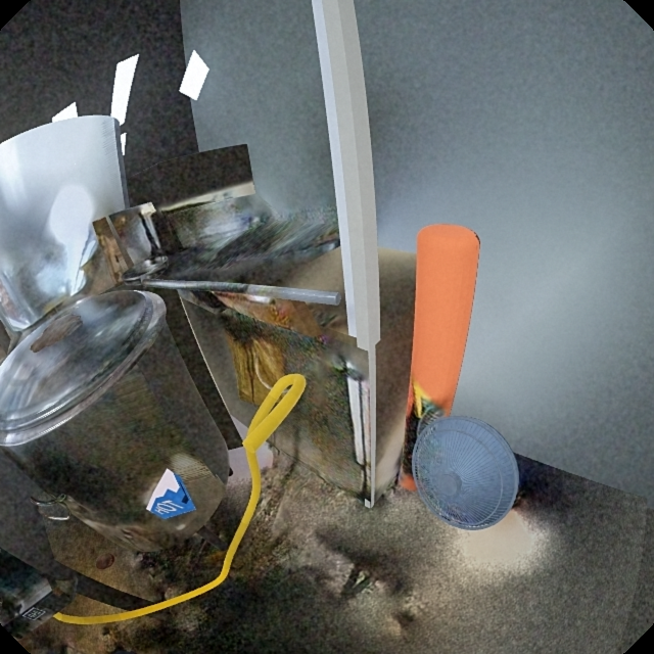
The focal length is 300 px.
(1) Does the camera see the yellow hose seen at [260, 430] at a greater distance than pixel [221, 491]?
Options: Yes | No
Solution: No
(2) Does the camera see the round metal lid seen at [68, 373] at a greater distance than the drum seen at [148, 433]?
Options: Yes | No
Solution: No
(3) Does the camera see pixel [255, 417] at a greater distance than pixel [165, 536]?
Options: No | Yes
Solution: No
(4) Does the camera see pixel [334, 294] at a greater distance than pixel [171, 363]?
Options: Yes | No
Solution: No
(5) Does the camera see pixel [296, 377] at a greater distance than pixel [275, 418]?
Options: No | Yes
Solution: Yes
(6) Estimate, in the real 3D scene, the distance from pixel [171, 363] to the round metal lid seen at [68, 373].
Options: 382 millimetres | 233 millimetres
Solution: 233 millimetres
